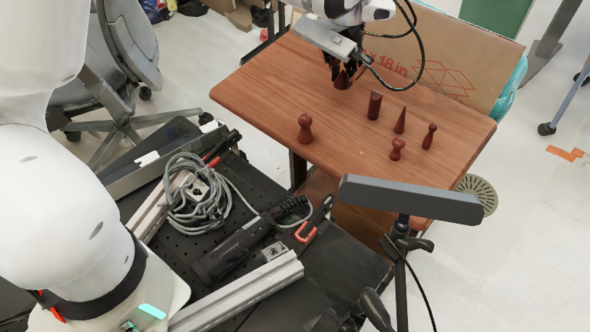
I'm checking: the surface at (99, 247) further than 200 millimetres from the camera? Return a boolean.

true

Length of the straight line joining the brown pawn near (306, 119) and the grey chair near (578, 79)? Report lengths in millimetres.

around 1403 millimetres

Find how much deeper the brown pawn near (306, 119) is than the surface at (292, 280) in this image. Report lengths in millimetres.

around 138 millimetres

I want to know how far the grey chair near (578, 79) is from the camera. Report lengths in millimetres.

around 1604 millimetres

